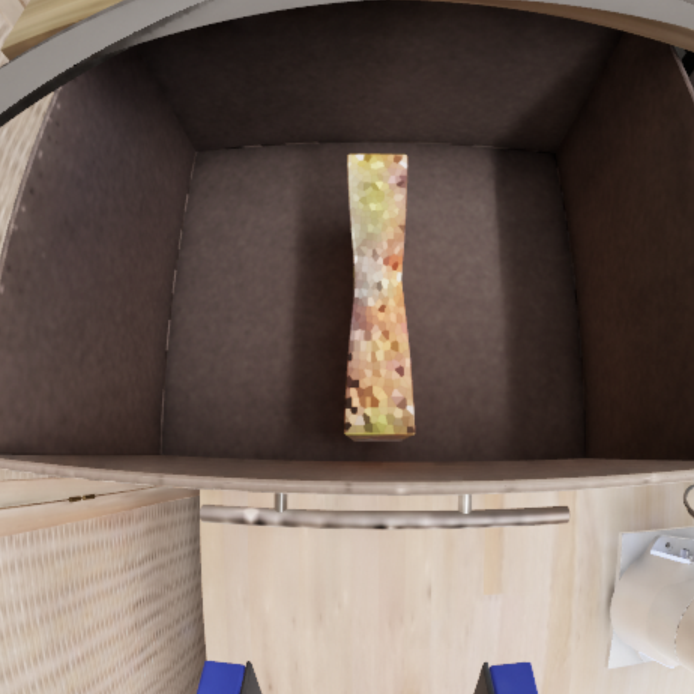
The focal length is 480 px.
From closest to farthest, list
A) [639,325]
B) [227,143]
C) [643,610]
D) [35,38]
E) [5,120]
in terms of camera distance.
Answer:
[5,120] → [35,38] → [639,325] → [227,143] → [643,610]

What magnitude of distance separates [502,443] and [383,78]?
28.5 cm

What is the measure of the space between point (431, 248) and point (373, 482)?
264 mm

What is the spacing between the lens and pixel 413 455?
0.336 metres

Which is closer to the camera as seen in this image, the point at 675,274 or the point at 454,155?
the point at 675,274

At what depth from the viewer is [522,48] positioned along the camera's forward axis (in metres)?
0.270

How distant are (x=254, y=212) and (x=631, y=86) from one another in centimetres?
30.2

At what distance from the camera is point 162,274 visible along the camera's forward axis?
0.356m

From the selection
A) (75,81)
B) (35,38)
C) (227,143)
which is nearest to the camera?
(35,38)

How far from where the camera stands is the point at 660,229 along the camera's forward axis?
0.747 ft

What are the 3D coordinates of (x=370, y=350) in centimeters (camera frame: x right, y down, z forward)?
(1.2, 0.2, 23.8)

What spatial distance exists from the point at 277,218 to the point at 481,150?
188mm

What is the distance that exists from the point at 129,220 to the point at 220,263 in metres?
0.095

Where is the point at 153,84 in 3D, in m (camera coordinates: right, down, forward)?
(-0.147, -0.200, 0.307)

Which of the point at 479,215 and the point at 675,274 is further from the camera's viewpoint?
the point at 479,215

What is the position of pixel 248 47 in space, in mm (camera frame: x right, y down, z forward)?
(-70, -208, 283)

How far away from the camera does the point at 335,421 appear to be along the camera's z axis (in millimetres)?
345

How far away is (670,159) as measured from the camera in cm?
20.9

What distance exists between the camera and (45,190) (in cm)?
20.3

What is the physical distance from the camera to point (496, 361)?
1.142 ft

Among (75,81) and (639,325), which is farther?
(639,325)

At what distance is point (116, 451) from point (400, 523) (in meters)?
0.185

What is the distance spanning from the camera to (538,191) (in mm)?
379
